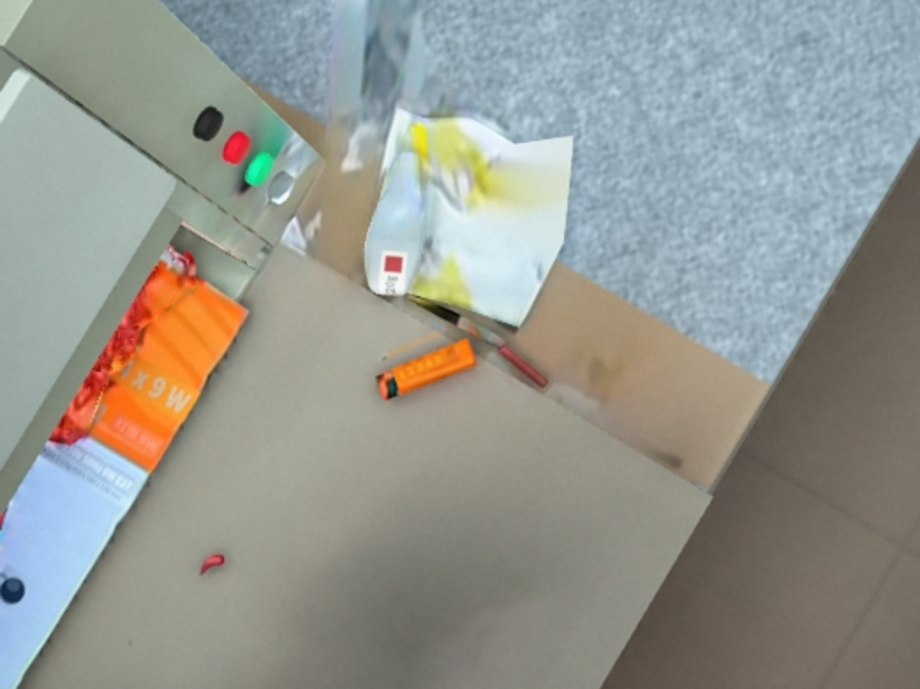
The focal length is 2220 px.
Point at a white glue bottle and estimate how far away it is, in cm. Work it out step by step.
Position in the image: (392, 244)
Edge pixels: (387, 294), (407, 150)
Apparent span = sqrt((407 - 387)^2 + (294 - 150)^2) = 145 px
True span: about 12.3 cm
Distance from the camera = focal length * true span / apparent span = 2220 * 12.3 / 145 = 188.3 cm
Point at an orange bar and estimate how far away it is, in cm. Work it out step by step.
Position in the image: (445, 365)
Edge pixels: (379, 389), (472, 351)
Apparent span = sqrt((472 - 379)^2 + (389 - 351)^2) = 100 px
True span: about 8.3 cm
Distance from the camera = focal length * true span / apparent span = 2220 * 8.3 / 100 = 184.3 cm
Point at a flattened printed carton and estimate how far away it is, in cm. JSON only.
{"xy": [134, 418], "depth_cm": 184.9}
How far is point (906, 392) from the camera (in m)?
2.480
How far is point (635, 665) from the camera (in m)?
2.465
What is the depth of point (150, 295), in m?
1.860
